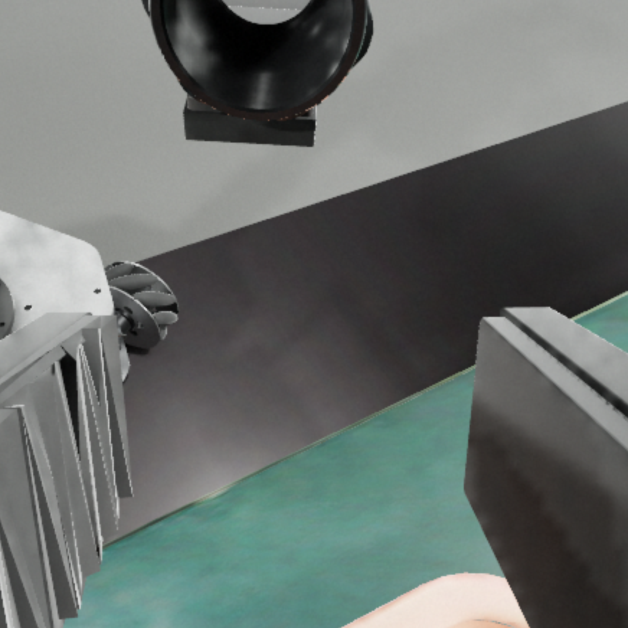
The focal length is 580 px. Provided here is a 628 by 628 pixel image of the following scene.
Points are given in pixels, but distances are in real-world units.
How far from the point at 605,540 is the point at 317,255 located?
1.445m

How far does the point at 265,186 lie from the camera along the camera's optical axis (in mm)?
1648

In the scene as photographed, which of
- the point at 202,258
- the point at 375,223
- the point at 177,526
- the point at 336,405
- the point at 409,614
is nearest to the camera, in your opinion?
the point at 409,614

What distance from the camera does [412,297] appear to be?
55.70 inches

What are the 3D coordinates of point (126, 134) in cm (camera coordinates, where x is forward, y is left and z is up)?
(175.6, 56.9, 53.9)

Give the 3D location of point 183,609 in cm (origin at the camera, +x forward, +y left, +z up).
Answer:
(24.2, 5.7, -12.9)

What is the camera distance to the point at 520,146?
6.175 ft

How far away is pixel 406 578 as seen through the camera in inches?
10.26

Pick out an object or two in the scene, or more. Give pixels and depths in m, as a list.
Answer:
- black hollow cylinder (239, 74): 0.125 m

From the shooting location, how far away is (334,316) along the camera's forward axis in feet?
4.441

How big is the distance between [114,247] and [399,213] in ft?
2.497

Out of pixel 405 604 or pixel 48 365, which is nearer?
pixel 48 365

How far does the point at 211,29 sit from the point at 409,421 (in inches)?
9.33

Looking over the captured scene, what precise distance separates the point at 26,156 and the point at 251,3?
1.731 meters

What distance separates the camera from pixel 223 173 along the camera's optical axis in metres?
1.671

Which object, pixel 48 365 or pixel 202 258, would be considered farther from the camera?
pixel 202 258

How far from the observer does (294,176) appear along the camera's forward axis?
168.9cm

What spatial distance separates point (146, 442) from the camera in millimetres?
1096
